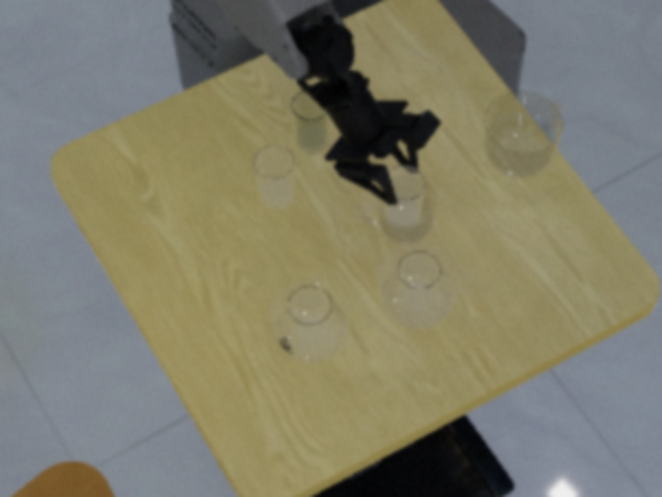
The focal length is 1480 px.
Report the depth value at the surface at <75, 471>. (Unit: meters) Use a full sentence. The surface at <75, 471> is at a depth of 2.12 metres.
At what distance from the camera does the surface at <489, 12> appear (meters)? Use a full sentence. The z-distance from the camera to the surface at <489, 12> is 2.79 metres.
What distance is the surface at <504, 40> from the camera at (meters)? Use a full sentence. The image puts the surface at <504, 40> at a depth of 2.75 metres.
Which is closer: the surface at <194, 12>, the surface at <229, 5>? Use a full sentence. Weighing the surface at <194, 12> against the surface at <229, 5> for camera distance, the nearer is the surface at <229, 5>.
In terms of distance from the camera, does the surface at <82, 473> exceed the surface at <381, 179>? yep
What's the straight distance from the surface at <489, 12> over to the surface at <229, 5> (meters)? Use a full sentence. The real-world distance between the surface at <489, 12> and the surface at <229, 5> is approximately 1.15 metres.
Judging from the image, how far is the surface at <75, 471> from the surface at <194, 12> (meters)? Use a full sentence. A string stretched from the surface at <75, 471> to the surface at <194, 12> would measure 0.93 metres.
